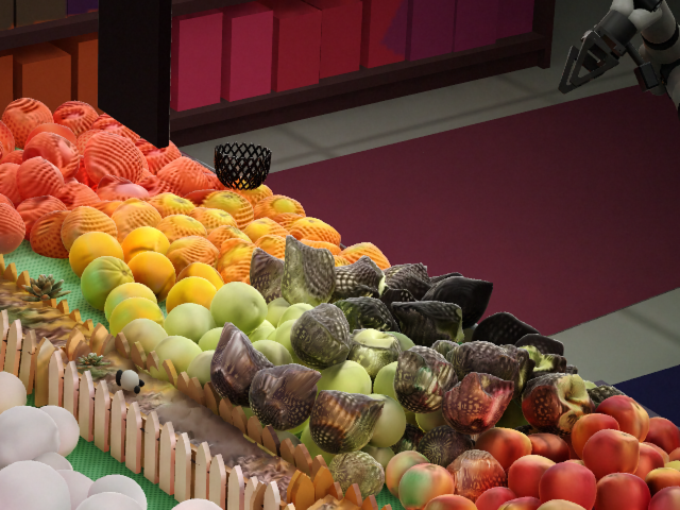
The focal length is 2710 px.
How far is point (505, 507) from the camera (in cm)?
354.6
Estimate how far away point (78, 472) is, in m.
3.553
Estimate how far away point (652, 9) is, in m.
4.409
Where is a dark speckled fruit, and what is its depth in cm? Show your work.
Position in the image: (322, 346)
Edge pixels: (308, 310), (334, 365)
Size in the image = √((334 - 308)² + (365 - 310)²) = 61 px
Physical size ≈ 8.8 cm
Depth = focal length × physical size / size in the image = 2710 × 8.8 / 61 = 391.0 cm
